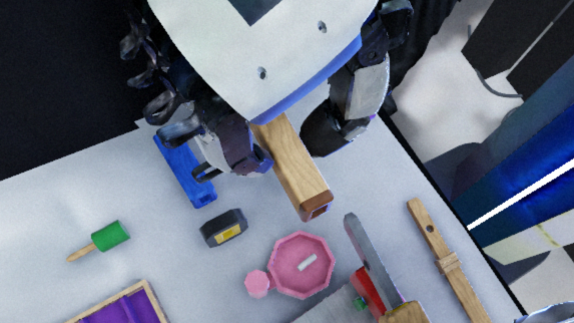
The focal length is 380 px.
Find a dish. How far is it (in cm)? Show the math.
Pixel: (297, 247)
Edge pixels: (247, 291), (330, 250)
Size in the image = √((330 - 247)² + (291 - 250)²) = 93 px
Physical size ≈ 8.2 cm
Distance from the camera = focal length · physical size / size in the image = 380 · 8.2 / 93 = 33.5 cm
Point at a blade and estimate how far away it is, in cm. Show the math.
Pixel: (368, 255)
Edge pixels: (343, 219), (397, 309)
Size in the image = √((397 - 343)² + (309 - 219)²) = 105 px
Physical size ≈ 6.5 cm
Distance from the camera = focal length · physical size / size in the image = 380 · 6.5 / 105 = 23.5 cm
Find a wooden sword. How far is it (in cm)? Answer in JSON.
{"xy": [454, 278], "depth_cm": 36.7}
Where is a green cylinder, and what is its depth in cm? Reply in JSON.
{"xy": [118, 231], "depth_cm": 32.1}
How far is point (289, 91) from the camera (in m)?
0.166
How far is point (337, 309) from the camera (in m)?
0.324
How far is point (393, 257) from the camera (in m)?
0.373
